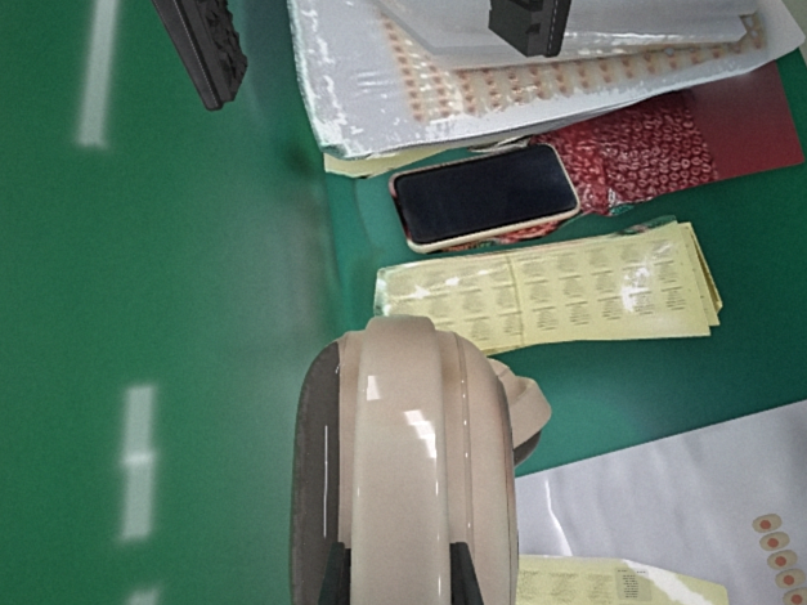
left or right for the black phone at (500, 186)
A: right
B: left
A
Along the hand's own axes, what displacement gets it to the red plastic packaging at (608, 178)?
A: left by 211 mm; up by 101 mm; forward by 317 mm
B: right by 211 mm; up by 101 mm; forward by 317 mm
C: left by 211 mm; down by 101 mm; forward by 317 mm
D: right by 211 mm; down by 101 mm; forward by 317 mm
B
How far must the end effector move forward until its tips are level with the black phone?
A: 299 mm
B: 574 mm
A
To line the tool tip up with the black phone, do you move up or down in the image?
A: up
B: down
A
